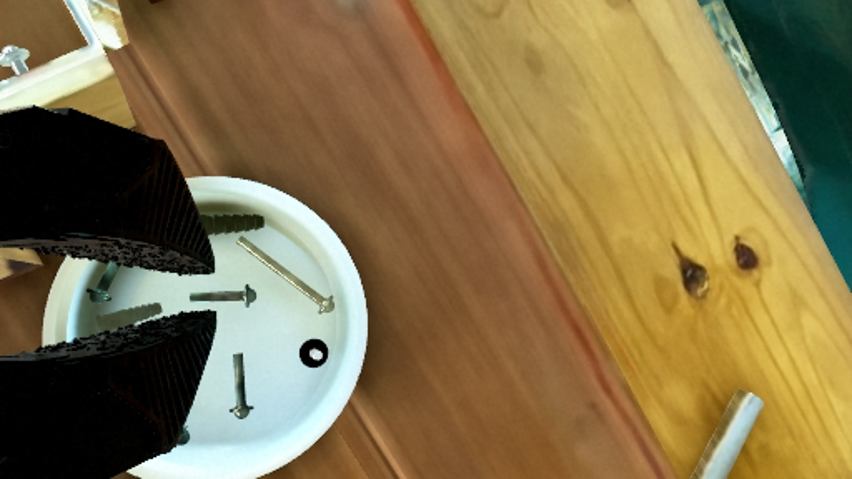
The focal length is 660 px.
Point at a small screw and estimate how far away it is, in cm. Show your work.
Position in the image: (245, 295)
Edges: (189, 296), (255, 296)
Apparent span = 255 − 189 = 66 px
Physical span ≈ 2.2 cm
Depth = focal length × physical span ÷ apparent span = 660 × 2.2 ÷ 66 = 22.0 cm
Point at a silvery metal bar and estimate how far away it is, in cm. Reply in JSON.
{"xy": [734, 438], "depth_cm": 49.0}
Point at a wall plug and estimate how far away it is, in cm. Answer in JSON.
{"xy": [213, 227], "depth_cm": 23.2}
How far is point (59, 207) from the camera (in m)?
0.12
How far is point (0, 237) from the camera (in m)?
0.11
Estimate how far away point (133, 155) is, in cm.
14.6
